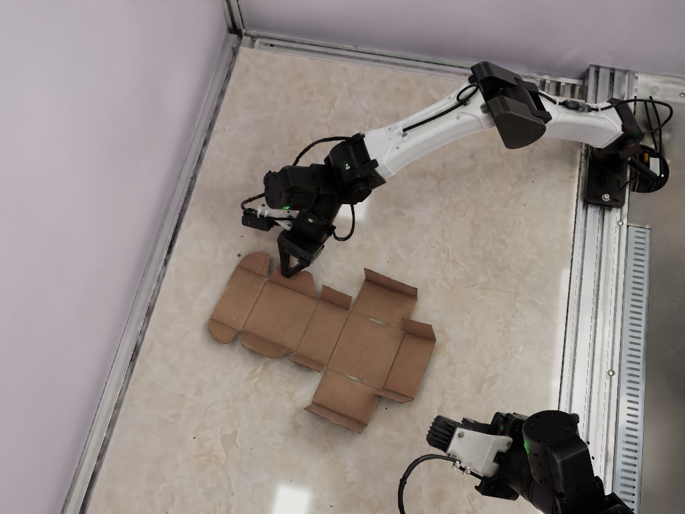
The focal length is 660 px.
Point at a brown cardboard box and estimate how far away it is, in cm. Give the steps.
Pixel: (250, 298)
Opposite edges: (224, 289), (423, 376)
Size in the image = sqrt((423 - 224)**2 + (376 - 289)**2) = 217 px
True size ~ 37.4 cm
Depth = focal length * true size / size in the image = 660 * 37.4 / 217 = 113.8 cm
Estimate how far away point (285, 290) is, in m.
1.157
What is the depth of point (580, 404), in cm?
107.2
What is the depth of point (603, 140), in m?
1.088
